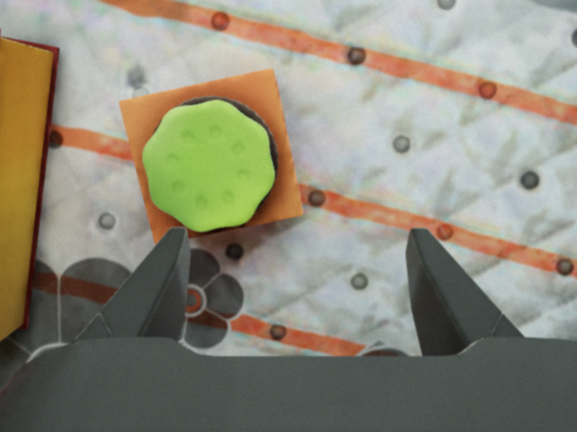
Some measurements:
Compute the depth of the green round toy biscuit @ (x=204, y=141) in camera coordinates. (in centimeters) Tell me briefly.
It's 19.4 cm away.
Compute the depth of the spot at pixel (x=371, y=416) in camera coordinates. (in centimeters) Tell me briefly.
It's 3.0 cm away.
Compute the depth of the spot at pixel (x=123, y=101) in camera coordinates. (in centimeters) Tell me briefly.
It's 21.1 cm away.
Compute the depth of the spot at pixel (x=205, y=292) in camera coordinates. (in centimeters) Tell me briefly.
It's 28.2 cm away.
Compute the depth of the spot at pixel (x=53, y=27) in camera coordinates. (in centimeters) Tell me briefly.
It's 26.1 cm away.
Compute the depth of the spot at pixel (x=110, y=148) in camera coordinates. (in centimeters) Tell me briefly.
It's 27.0 cm away.
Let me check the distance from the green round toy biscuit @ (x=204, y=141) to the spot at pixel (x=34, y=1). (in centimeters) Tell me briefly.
approx 13.1 cm
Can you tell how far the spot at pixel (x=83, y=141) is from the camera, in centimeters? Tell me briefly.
Roughly 27.0 cm.
